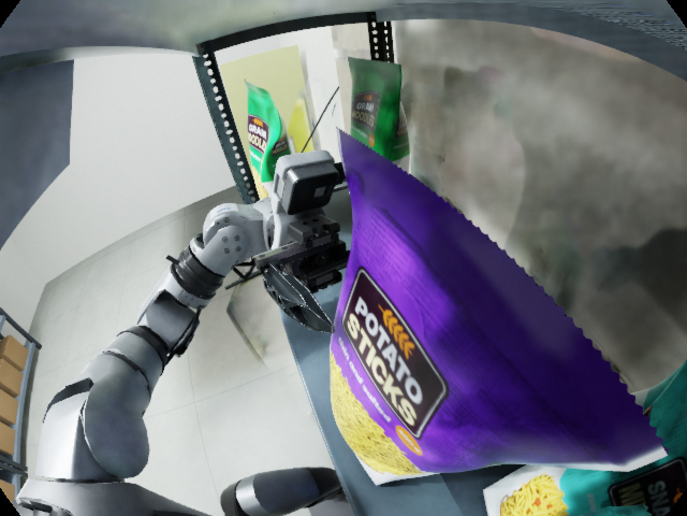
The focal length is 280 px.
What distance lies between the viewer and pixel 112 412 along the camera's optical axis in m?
0.129

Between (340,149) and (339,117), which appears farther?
(339,117)

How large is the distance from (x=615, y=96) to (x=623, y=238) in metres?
0.171

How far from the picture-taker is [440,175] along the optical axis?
58.6cm

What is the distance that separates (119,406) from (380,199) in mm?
225

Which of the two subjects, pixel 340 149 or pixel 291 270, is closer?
pixel 340 149

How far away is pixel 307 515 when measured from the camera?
756mm

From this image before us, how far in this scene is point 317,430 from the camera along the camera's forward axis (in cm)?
101.3

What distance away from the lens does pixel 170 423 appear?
3.421 feet

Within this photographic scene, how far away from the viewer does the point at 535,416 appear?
66mm

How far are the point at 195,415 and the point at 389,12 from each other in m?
1.604

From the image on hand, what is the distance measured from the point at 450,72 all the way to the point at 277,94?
5.174ft

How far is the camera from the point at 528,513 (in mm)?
126

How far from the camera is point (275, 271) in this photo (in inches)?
8.24

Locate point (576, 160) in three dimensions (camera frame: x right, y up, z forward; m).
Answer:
(0.302, 0.126, 0.266)

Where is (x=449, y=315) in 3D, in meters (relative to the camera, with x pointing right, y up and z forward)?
(0.040, -0.022, 0.101)

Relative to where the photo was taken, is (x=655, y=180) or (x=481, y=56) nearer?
(x=655, y=180)
